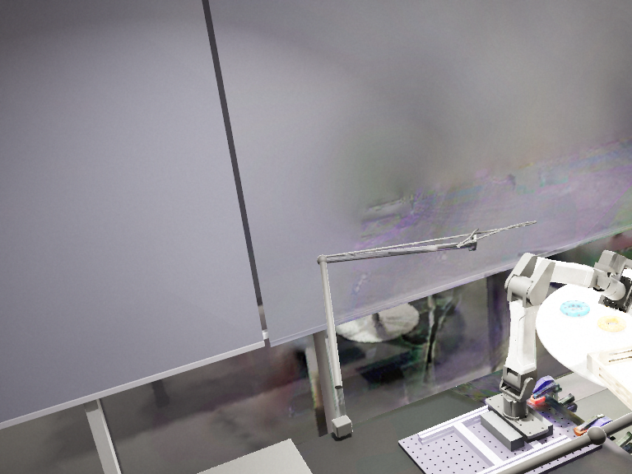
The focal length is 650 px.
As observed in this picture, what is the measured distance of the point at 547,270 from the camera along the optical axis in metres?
1.688

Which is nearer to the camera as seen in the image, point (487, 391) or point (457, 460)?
point (457, 460)

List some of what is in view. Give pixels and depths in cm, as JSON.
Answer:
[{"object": "blue ring", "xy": [573, 304], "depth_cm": 225.1}, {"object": "orange ring", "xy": [621, 322], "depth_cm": 208.3}]

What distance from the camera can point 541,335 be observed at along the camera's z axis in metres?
2.124

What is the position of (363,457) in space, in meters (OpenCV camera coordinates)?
(0.134, 0.625, 1.853)

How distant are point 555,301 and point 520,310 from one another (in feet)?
2.249

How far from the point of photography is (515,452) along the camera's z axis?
176.7cm

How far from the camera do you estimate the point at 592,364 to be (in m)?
1.876

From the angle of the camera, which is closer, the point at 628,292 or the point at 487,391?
the point at 628,292

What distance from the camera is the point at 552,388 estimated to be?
6.446 ft

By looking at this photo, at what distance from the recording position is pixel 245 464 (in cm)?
175.8

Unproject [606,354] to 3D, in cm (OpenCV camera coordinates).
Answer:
(84.5, 34.1, 189.6)

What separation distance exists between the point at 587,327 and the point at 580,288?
0.988ft

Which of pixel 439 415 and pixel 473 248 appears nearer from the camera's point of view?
pixel 439 415

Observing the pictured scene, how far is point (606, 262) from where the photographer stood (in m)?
1.861

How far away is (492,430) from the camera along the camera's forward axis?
1.834 m

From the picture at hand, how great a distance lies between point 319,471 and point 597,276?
0.945 m

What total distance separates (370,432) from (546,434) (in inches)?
19.55
